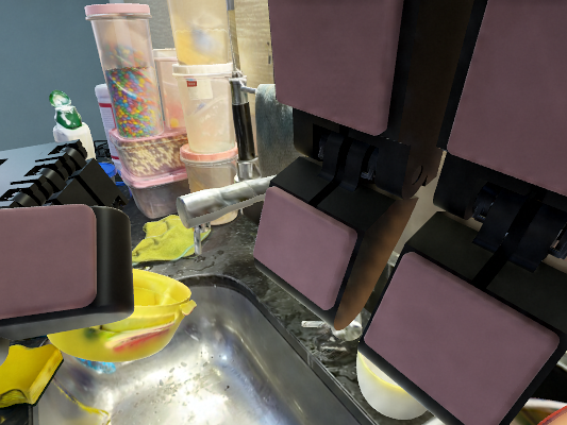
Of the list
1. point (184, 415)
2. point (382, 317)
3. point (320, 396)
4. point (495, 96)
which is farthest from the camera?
point (184, 415)

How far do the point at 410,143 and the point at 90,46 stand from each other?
1.759 metres

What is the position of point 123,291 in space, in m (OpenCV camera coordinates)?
(-0.034, 0.017, 0.076)

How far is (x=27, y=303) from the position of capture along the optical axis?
6.4cm

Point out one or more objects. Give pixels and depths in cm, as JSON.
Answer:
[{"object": "chrome tap", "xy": [190, 216], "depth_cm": 28.4}]

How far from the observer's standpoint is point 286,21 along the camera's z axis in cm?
5.9

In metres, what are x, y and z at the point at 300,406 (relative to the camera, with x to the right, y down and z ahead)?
(0.023, 0.270, 0.504)

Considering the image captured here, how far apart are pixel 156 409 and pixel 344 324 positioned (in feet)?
1.956

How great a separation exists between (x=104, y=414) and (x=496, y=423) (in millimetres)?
646

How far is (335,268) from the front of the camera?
71 mm

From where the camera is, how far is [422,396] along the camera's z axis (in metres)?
0.066

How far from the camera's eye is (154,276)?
1.586 ft

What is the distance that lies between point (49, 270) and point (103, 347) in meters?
0.325

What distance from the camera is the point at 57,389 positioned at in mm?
485

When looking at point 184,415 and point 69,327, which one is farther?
point 184,415

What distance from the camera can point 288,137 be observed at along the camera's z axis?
42.9cm

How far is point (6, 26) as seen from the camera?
1.292 meters

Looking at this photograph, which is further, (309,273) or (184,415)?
(184,415)
